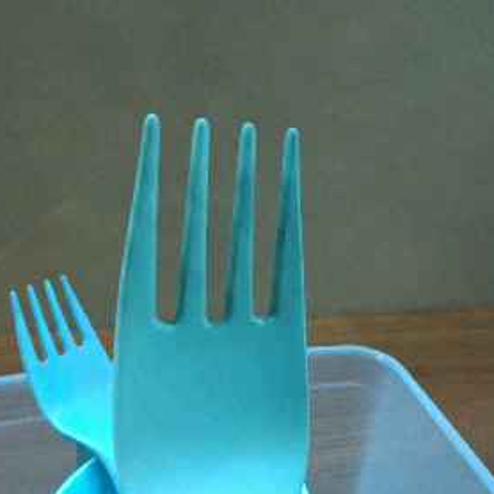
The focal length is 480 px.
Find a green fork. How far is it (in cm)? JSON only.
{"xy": [233, 459], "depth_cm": 6.5}
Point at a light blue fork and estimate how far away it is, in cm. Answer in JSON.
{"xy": [70, 384], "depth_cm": 15.7}
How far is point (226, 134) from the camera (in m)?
0.353
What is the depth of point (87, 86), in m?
0.318
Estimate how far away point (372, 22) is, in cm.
34.5
